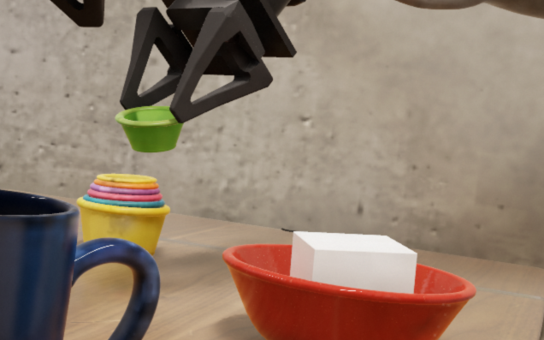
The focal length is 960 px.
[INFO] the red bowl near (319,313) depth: 55.0 cm
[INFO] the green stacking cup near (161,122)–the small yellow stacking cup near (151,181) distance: 24.3 cm
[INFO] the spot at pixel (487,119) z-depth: 114.1 cm
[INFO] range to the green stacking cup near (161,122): 65.3 cm
